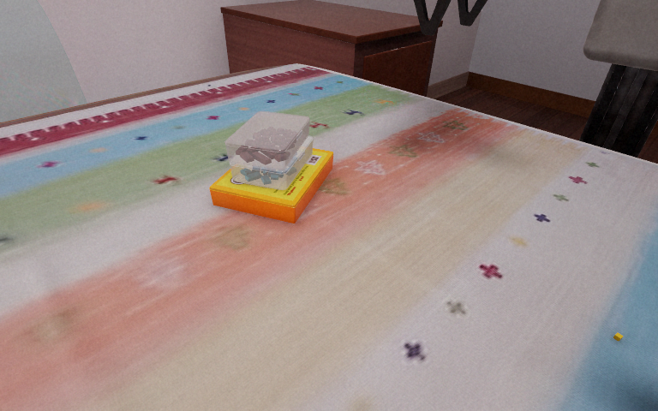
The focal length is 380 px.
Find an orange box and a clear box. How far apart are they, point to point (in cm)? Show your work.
Orange box: at (220, 192), depth ≈ 39.8 cm
Clear box: at (271, 147), depth ≈ 37.5 cm
Difference in the image plane ≈ 7.1 cm
Depth difference = 39.8 - 37.5 = 2.3 cm
Total distance = sqrt(difference in the image plane^2 + depth difference^2) = sqrt(7.1^2 + 2.3^2) = 7.5 cm
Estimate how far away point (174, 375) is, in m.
0.252
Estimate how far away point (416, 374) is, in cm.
25.7
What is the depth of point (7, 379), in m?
0.247
